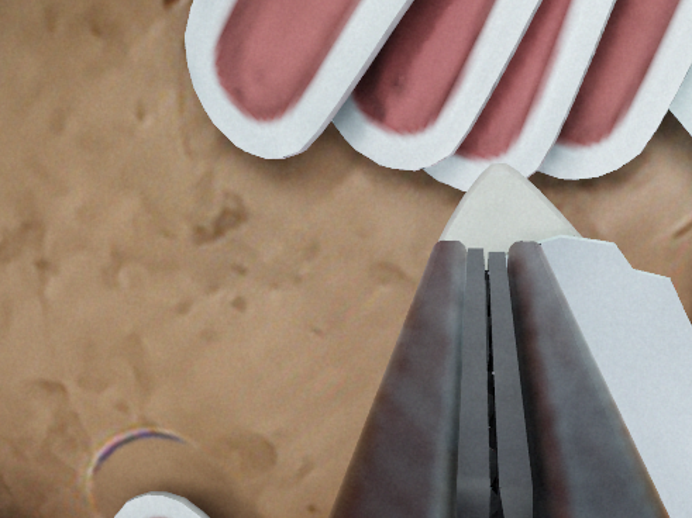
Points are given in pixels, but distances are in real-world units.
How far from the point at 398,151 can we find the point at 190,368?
0.121 meters

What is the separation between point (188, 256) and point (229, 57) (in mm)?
74

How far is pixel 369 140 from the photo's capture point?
0.789ft

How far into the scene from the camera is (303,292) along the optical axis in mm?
272

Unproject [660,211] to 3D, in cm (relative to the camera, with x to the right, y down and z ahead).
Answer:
(10.8, -1.6, 23.6)

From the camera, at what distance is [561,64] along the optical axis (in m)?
0.210

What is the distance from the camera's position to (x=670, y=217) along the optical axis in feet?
0.773

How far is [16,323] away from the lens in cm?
30.0

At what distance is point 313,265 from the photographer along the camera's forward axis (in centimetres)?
26.8

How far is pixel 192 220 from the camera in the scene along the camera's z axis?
273 mm

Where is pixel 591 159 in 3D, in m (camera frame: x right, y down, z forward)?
(0.079, -0.031, 0.227)

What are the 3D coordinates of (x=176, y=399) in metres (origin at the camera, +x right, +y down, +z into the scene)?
(-0.064, 0.057, 0.296)

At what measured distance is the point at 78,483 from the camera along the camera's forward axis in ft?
1.041

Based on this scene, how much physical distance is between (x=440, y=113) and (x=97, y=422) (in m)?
0.188

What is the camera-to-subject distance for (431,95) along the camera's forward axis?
224 millimetres

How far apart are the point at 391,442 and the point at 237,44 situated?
0.693ft
